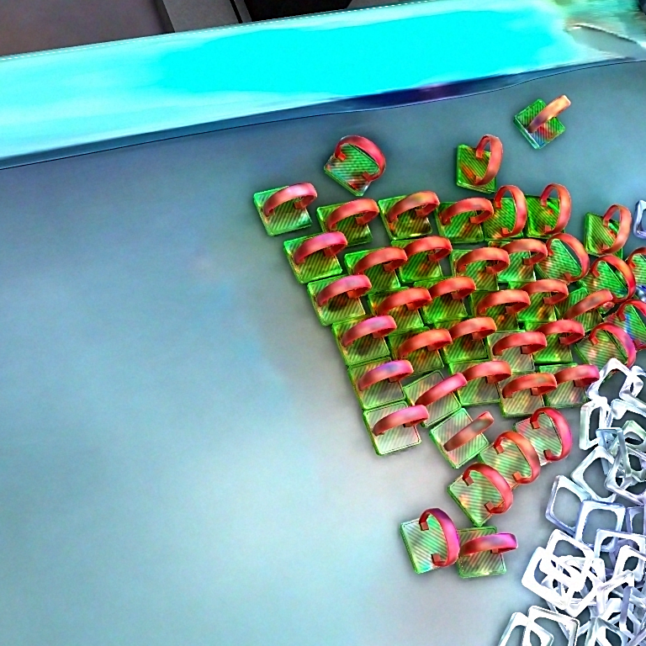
**Give me the range from the camera to the spot at pixel 193,71. No need to be exact.**
4ft

**Give me the range from the camera to the spot at pixel 473,380. No need to be exact.**
4ft

**Give me the range from the camera to the spot at pixel 163,569. No need to be exact.**
4ft

**Give me the range from the camera to the spot at pixel 384,20. No need to be exact.**
5ft

**Give me the range from the camera to the spot at pixel 560,536. No need to be exact.**
4ft

**Give me the range from the camera to the spot at pixel 543,587. No need to be exact.**
4ft

